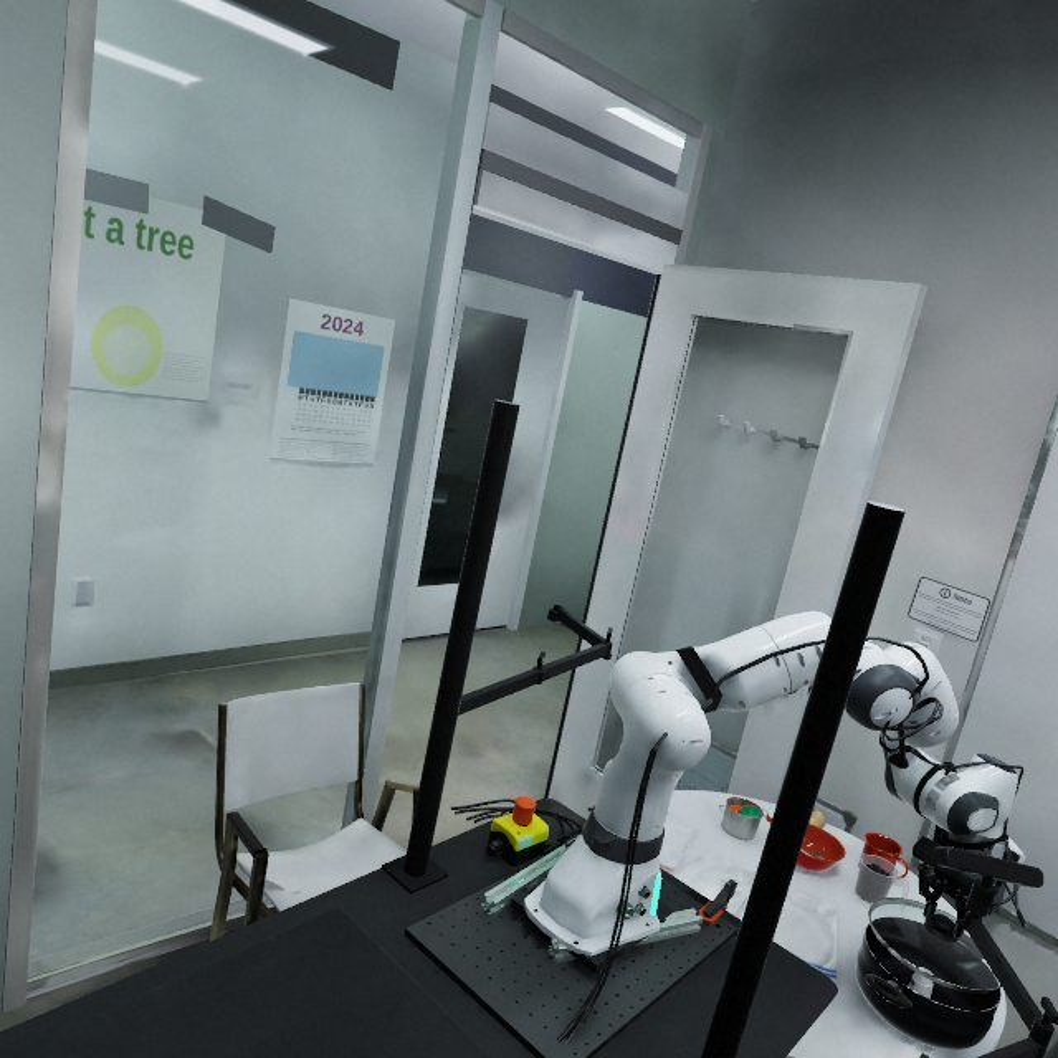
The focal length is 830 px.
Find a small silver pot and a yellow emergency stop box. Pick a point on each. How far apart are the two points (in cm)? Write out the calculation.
Small silver pot: pixel (744, 830), depth ~ 206.2 cm
Yellow emergency stop box: pixel (513, 848), depth ~ 140.5 cm
Difference across the image ~ 60.2 cm
Depth difference = 206.2 - 140.5 = 65.7 cm
Total distance = sqrt(difference across the image**2 + depth difference**2) = sqrt(60.2**2 + 65.7**2) = 89.1 cm
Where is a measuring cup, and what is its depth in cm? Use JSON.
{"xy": [878, 888], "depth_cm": 188.6}
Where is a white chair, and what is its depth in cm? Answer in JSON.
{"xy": [248, 772], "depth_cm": 224.8}
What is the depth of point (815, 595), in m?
2.45
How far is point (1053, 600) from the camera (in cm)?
217.5
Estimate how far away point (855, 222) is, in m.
2.56
